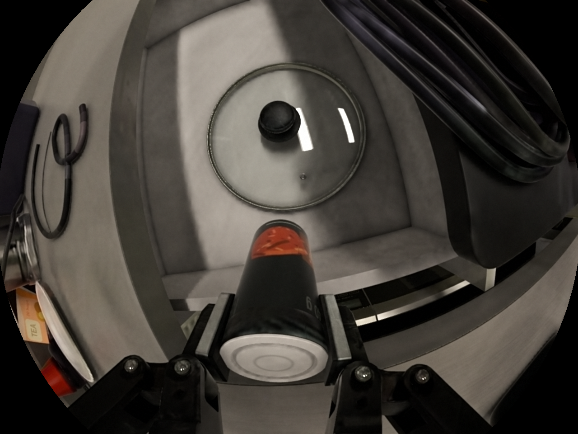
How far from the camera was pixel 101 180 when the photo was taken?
119 mm

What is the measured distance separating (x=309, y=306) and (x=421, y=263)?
155 mm

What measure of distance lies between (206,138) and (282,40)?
0.766 ft

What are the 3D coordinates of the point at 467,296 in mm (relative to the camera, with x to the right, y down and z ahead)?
(294, 131, 222)

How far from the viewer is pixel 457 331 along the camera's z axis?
0.344 feet

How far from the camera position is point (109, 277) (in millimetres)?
126

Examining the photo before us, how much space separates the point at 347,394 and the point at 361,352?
0.79 inches

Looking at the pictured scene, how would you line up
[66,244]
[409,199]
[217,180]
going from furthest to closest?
[217,180]
[409,199]
[66,244]

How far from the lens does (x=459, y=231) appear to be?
0.218ft

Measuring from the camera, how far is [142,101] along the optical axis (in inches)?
12.29

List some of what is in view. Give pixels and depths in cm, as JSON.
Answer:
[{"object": "small black spice jar", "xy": [281, 271], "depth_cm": 8.2}]

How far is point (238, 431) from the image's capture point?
0.427ft

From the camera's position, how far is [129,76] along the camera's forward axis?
13.1 centimetres

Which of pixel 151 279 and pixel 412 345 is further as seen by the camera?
pixel 151 279

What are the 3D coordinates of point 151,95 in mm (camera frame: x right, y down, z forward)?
(-297, -263, 308)

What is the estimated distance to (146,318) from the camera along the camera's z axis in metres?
0.12

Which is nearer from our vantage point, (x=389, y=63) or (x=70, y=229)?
(x=389, y=63)

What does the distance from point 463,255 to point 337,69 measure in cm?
33.1
